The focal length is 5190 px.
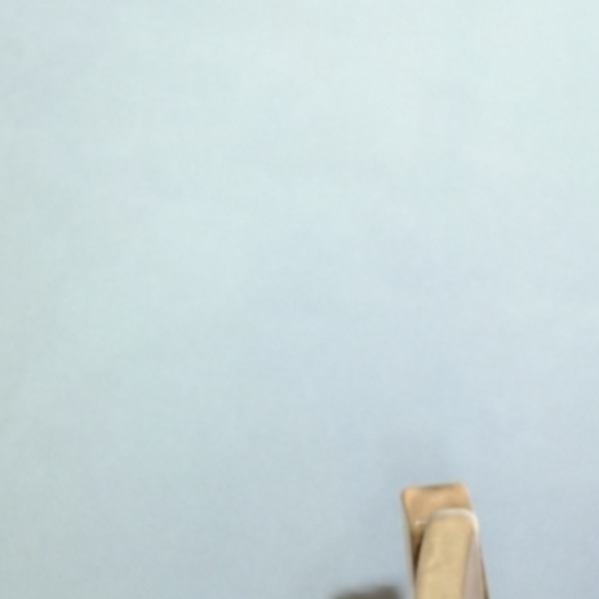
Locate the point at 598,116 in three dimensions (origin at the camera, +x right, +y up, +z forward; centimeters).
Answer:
(13.9, 8.5, 241.6)

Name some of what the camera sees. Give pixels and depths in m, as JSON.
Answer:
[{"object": "chair", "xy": [443, 520], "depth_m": 2.413}]

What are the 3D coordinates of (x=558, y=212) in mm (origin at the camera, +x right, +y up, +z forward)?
(122, 41, 2453)

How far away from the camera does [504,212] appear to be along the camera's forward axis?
245.2 centimetres

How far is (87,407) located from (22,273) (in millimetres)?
89

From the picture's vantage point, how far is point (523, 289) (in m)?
2.483

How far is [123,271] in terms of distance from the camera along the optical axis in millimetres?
2474

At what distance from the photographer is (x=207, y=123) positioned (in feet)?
7.930

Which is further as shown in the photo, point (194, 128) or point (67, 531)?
point (67, 531)

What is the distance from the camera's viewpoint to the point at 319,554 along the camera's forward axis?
259.1 centimetres

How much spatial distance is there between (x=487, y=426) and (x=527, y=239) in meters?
0.119

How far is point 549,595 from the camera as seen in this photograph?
8.565ft

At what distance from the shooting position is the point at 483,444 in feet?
8.352

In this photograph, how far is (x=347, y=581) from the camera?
260.3 centimetres

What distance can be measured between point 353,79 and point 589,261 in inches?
6.19

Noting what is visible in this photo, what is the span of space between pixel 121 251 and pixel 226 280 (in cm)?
5.3
